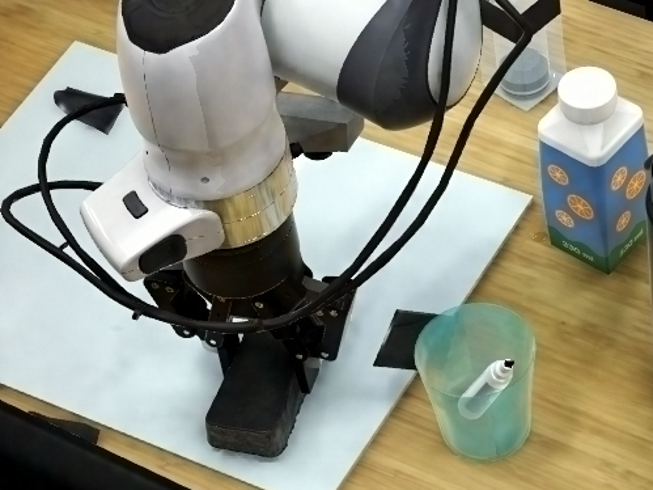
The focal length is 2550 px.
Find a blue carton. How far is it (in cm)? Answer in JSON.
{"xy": [600, 222], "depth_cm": 171.9}
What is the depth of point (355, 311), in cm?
175.7
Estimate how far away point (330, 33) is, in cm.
148.3
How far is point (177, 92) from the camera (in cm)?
145.0
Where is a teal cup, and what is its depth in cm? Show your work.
Pixel: (459, 359)
Edge pixels: (475, 302), (475, 460)
Size in pixels = 460 − 302 = 158 px
Physical size ≈ 10.4 cm
Distance from the camera = focal length × physical size ÷ size in pixels = 2550 × 10.4 ÷ 158 = 167.8 cm
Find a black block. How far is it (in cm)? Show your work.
Pixel: (238, 405)
Edge pixels: (222, 379), (298, 415)
Size in pixels = √((298 − 222)² + (415 − 379)²) = 84 px
Physical size ≈ 5.6 cm
Distance from the camera = focal length × physical size ÷ size in pixels = 2550 × 5.6 ÷ 84 = 170.0 cm
